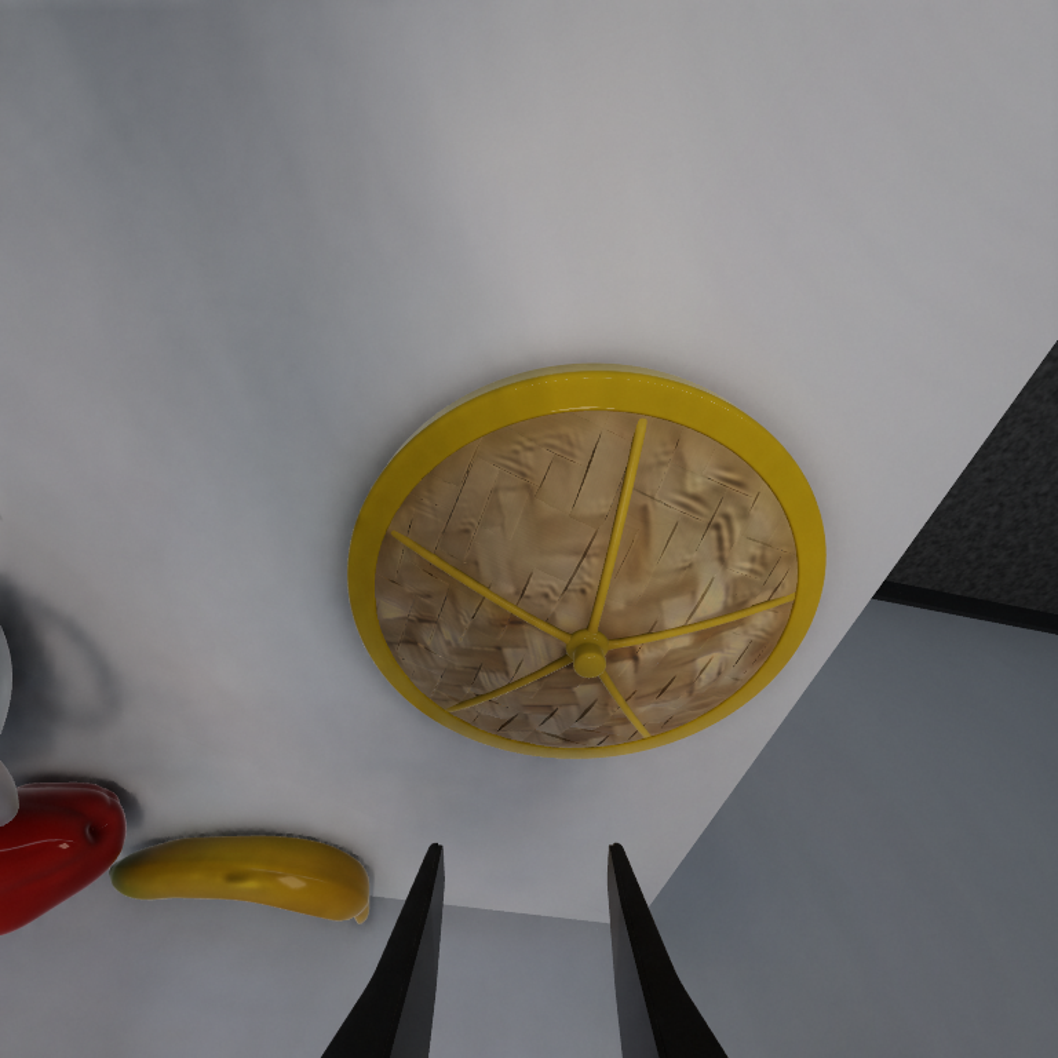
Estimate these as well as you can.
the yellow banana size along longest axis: 6.9 inches.
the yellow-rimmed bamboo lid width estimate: 8.2 inches.
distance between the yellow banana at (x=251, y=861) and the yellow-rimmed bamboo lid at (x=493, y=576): 11.9 inches.
